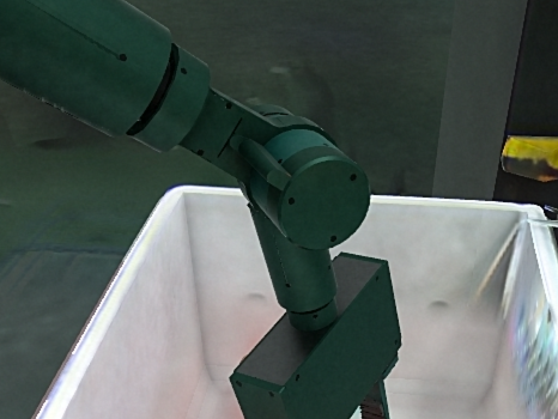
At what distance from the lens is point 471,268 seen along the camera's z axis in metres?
0.676

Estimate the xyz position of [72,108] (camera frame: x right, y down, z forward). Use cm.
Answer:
(-9.3, -4.4, 36.0)

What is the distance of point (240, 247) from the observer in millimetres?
700

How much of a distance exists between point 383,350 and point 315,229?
8.68 inches

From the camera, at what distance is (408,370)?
743 millimetres

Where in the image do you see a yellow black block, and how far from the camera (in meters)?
(535,164), 0.688 meters

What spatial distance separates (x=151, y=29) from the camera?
0.365 meters

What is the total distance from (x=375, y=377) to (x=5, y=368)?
1316 mm

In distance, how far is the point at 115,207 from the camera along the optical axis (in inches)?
90.57

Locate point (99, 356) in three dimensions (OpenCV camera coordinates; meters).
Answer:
(-0.117, 0.097, 0.495)

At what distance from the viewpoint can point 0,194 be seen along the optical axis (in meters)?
2.374

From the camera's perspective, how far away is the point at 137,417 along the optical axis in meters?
0.570

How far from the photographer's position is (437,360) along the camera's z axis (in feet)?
2.403
